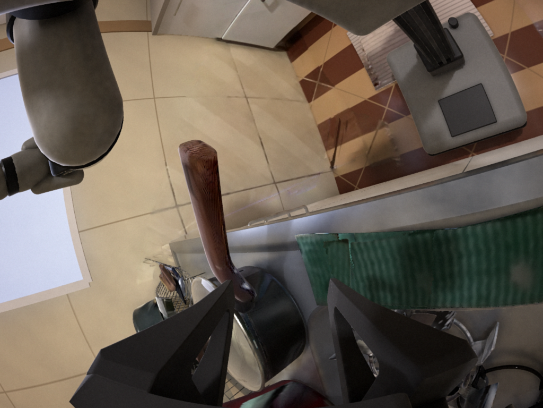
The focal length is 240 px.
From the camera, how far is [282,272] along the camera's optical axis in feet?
0.973

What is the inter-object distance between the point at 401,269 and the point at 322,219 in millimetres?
85

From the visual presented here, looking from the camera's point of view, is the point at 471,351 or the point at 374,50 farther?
the point at 374,50

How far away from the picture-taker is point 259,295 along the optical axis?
0.877 feet

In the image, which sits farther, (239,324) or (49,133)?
(239,324)

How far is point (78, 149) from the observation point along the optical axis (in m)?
0.125

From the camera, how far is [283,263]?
0.289m

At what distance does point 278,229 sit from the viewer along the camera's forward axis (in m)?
0.273

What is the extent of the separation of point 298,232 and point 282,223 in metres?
0.024

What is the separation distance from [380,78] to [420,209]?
1173 millimetres

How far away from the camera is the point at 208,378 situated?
76 mm

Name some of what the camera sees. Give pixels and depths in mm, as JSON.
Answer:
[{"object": "saucepan", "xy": [269, 296], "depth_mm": 271}, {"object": "metal stove grate", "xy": [463, 389], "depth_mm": 147}]

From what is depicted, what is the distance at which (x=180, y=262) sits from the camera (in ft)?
2.402

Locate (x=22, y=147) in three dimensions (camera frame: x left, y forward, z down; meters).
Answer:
(0.420, 0.231, -0.094)

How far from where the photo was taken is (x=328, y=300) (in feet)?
0.361

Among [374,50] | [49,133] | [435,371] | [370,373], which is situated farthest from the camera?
[374,50]

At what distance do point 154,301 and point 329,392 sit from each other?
55.0 cm

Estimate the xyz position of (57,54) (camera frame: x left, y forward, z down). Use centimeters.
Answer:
(14.5, 9.0, -10.1)
